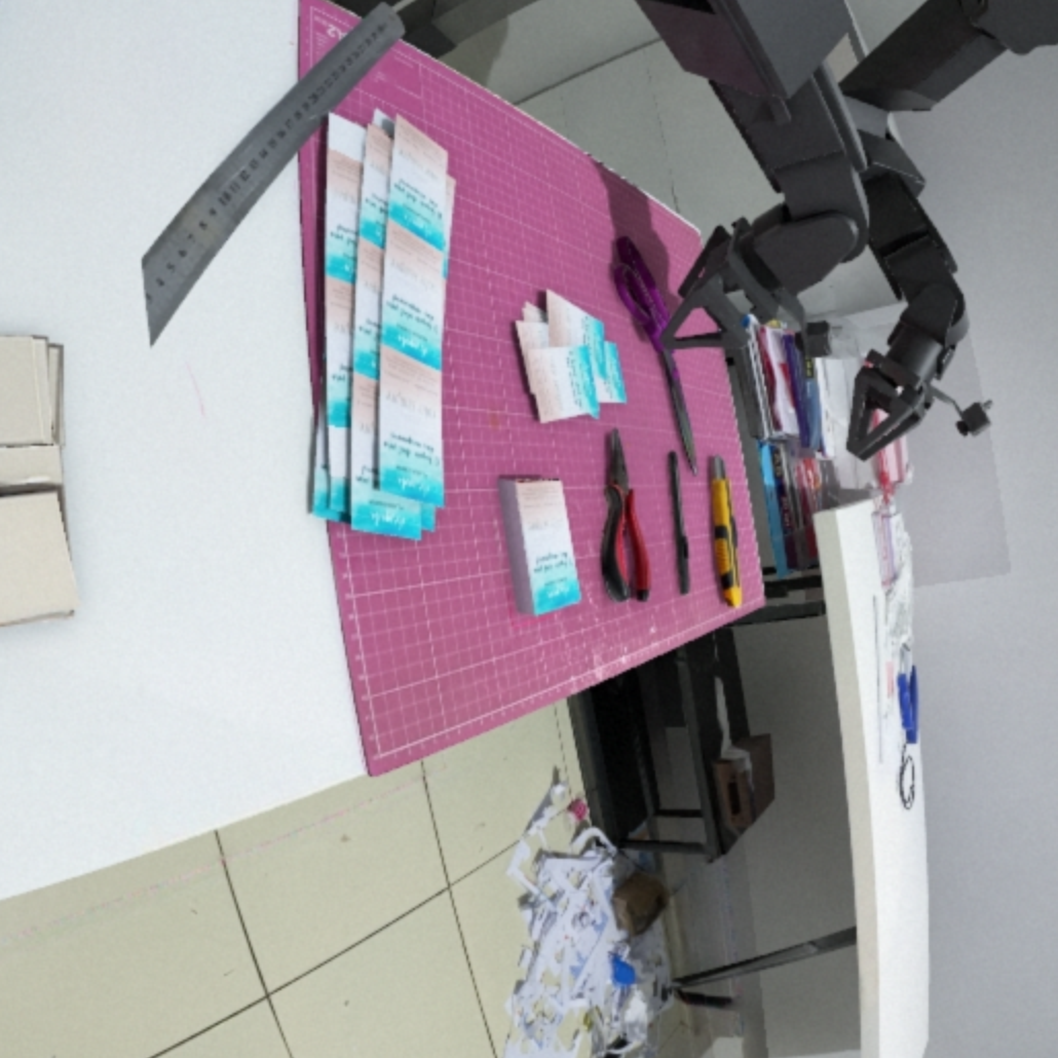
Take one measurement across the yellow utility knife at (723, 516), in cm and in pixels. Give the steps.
True span ≈ 15.4 cm
Opposite edges: (719, 456), (731, 608)
Apparent span = √((731 − 719)² + (608 − 456)²) = 152 px
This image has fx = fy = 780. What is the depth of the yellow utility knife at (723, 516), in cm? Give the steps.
Depth = focal length × true span ÷ apparent span = 780 × 15.4 ÷ 152 = 79.0 cm
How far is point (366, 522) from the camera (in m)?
0.363
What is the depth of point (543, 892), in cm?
163.6
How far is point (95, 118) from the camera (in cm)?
26.3
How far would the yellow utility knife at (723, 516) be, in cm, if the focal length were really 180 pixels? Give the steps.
Depth = focal length × true span ÷ apparent span = 180 × 15.4 ÷ 152 = 18.2 cm
